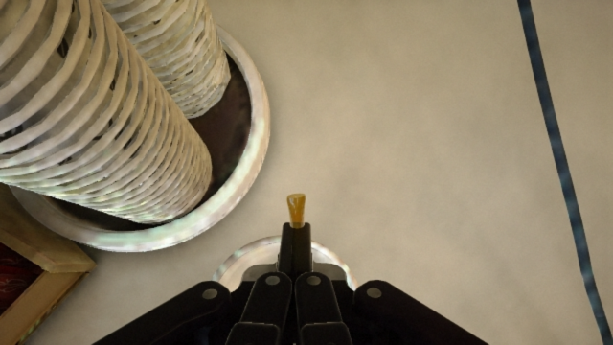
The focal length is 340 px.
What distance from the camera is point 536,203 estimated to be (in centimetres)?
32.2

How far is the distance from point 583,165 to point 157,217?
0.39 meters

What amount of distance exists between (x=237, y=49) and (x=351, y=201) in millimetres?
175

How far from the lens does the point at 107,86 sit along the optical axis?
135 mm

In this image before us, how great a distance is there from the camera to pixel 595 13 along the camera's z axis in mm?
379

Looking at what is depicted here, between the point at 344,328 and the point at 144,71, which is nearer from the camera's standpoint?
the point at 344,328

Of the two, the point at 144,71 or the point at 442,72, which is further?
the point at 442,72

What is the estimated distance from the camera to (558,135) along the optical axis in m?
0.21

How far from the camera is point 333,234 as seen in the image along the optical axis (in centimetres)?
31.0

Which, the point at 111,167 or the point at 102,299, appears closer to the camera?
the point at 111,167

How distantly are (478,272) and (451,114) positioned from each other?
15.1cm

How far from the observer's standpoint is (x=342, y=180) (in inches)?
12.70

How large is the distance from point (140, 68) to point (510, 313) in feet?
1.10

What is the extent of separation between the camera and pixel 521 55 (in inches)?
14.28

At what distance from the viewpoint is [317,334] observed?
0.274 feet

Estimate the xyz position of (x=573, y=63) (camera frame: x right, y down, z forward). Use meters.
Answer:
(0.280, -0.114, 0.362)

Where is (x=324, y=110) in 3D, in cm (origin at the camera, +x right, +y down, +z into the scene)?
(1.7, -6.1, 34.0)
